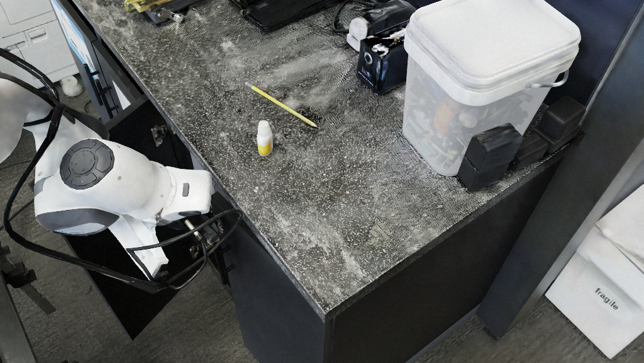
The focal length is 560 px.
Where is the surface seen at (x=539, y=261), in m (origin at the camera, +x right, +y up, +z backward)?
(0.537, -0.198, -1.377)

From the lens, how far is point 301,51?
3.946ft

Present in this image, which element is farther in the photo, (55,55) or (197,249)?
(55,55)

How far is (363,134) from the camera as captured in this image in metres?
1.060

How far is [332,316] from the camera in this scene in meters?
0.866

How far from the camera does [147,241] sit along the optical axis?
85.1cm

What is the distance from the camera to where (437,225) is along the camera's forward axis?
0.939 m

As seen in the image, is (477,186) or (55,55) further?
(55,55)

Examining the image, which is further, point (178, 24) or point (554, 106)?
point (178, 24)

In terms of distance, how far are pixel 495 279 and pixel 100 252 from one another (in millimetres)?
1047

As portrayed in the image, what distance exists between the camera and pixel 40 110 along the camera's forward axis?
27.96 inches

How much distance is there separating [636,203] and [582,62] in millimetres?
682

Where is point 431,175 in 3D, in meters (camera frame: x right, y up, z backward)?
(0.198, 0.011, -1.004)

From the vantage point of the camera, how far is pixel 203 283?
181.1 cm

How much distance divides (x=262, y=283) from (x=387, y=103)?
431 millimetres

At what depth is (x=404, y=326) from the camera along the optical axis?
1.272 m

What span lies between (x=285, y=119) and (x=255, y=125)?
59 millimetres
